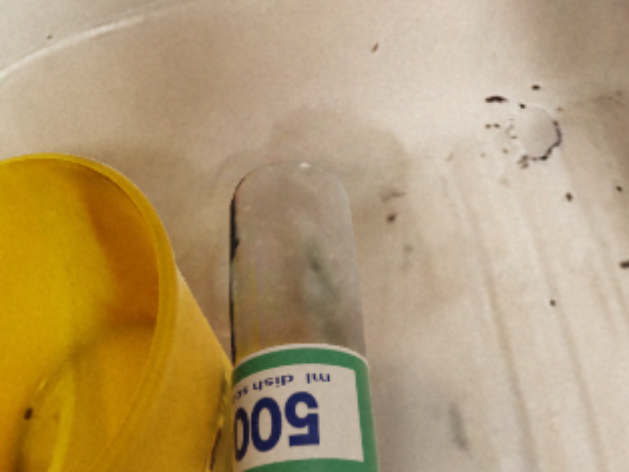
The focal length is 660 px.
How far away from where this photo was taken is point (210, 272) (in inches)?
12.77

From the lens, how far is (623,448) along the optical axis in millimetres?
223

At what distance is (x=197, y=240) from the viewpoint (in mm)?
339

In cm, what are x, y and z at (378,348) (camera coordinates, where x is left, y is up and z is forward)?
(-2.8, -4.8, 27.7)

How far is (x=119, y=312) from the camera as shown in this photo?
30.8 cm

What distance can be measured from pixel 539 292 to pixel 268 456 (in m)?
0.137

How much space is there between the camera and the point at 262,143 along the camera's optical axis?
1.168 ft

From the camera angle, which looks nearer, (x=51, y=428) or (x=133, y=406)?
(x=133, y=406)

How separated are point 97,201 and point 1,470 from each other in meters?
0.148

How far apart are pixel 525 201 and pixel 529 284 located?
1.73 inches

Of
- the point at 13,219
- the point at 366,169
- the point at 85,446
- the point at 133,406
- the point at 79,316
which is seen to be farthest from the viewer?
the point at 366,169

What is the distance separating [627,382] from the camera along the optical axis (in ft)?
0.777

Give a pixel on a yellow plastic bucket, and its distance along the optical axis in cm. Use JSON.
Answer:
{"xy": [19, 330], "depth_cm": 29.2}

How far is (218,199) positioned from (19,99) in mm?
120

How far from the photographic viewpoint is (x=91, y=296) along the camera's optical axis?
0.298 metres

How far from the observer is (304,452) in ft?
0.671

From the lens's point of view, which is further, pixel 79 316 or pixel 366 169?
pixel 366 169

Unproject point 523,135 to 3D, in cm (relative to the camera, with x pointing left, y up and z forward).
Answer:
(-10.5, 5.2, 31.8)
